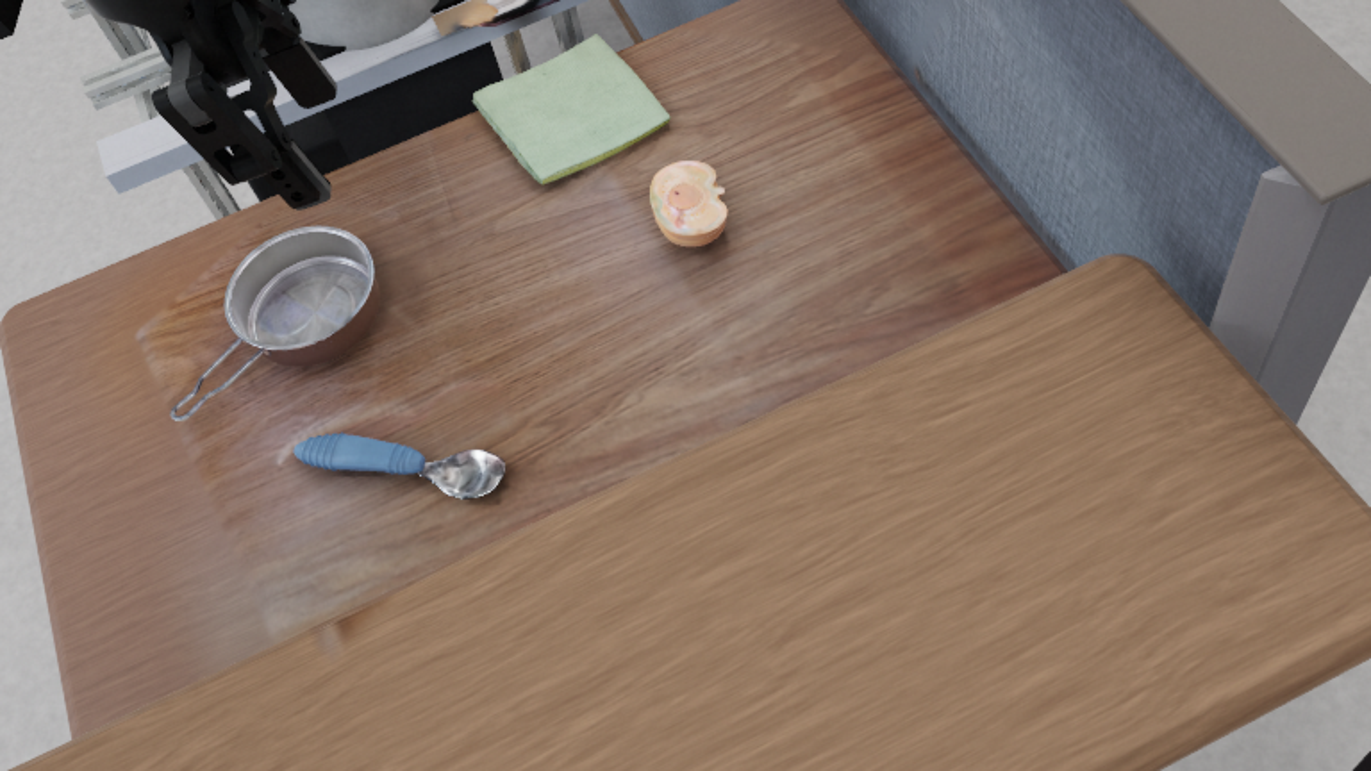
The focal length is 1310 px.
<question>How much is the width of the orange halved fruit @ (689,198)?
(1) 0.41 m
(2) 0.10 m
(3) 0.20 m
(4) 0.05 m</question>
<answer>(4) 0.05 m</answer>
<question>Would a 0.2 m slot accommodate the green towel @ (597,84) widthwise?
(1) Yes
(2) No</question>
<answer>(1) Yes</answer>
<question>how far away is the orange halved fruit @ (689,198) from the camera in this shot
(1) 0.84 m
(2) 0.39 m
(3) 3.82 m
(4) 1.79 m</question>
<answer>(1) 0.84 m</answer>
